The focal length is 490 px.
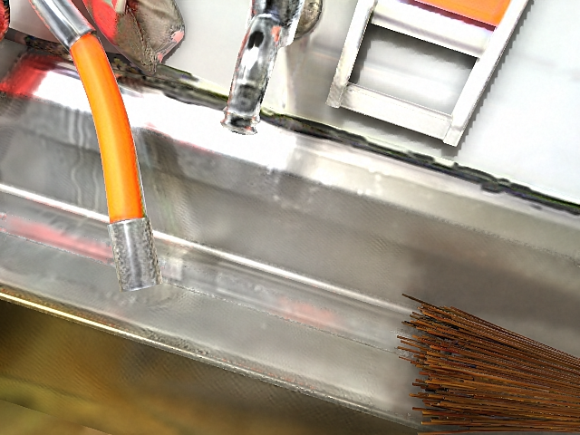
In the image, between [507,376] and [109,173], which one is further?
[507,376]

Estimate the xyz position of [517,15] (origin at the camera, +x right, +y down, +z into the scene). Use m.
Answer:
(0.136, -0.120, 0.293)

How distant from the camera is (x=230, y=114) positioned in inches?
9.82

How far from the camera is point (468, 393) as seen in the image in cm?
30.1

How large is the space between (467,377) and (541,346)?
7.4 centimetres

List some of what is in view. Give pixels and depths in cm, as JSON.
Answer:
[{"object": "orange hose", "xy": [136, 255], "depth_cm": 27.9}, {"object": "chrome tap", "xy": [264, 38], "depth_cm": 24.2}, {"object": "brown whisk brush", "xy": [466, 370], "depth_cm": 31.0}]

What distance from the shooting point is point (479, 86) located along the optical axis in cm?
31.7

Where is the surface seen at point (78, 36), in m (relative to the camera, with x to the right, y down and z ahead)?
(-0.123, -0.105, 0.286)

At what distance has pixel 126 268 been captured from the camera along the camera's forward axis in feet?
0.914

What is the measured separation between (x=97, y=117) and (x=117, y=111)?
0.012 meters

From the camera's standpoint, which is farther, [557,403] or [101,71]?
[557,403]

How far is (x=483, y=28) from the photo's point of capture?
305mm

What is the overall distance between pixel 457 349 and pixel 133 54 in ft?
0.965

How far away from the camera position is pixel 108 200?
285 mm

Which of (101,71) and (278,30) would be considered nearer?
(278,30)

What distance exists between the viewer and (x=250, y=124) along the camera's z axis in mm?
252

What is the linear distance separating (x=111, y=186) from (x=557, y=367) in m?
0.312

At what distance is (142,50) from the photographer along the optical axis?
0.340m
